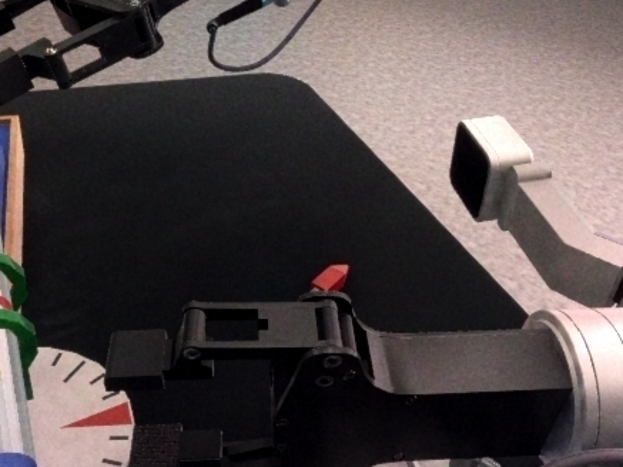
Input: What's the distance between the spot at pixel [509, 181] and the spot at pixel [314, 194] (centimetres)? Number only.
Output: 32.0
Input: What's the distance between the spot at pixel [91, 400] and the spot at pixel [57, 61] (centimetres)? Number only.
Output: 16.3
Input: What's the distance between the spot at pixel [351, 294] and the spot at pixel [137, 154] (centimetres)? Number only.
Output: 26.4
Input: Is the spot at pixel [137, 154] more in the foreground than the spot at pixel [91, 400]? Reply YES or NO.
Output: NO
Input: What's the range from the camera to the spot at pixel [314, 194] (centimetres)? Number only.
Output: 62.9
